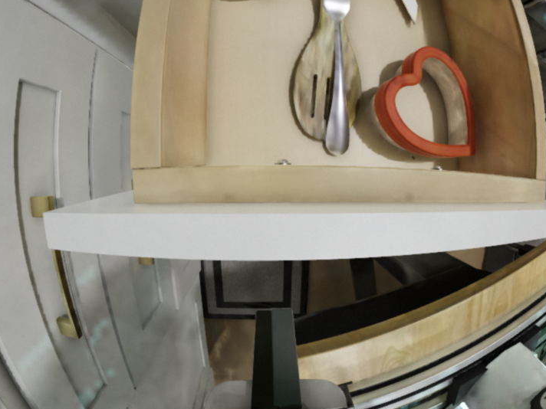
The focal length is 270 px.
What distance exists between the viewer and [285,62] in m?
0.212

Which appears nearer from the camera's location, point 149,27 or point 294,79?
point 149,27

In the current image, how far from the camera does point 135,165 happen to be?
0.397ft

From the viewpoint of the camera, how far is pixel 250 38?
208 millimetres

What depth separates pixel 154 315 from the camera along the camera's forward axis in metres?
0.450

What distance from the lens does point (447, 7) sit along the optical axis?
0.629ft

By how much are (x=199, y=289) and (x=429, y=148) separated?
2.788 ft

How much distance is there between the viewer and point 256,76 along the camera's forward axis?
8.41 inches

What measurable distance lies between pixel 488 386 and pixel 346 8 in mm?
454

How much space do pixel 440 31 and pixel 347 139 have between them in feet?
0.597

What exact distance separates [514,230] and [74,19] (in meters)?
0.459

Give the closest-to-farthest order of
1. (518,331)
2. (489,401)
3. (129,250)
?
(129,250) < (489,401) < (518,331)

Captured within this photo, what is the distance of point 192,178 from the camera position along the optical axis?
12.3cm

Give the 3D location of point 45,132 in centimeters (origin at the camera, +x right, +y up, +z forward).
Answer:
(-22.6, 7.2, 18.9)

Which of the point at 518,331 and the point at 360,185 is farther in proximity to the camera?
the point at 518,331

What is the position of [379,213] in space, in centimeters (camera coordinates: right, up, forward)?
(4.3, -0.3, 10.0)

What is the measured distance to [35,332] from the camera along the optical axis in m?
0.154
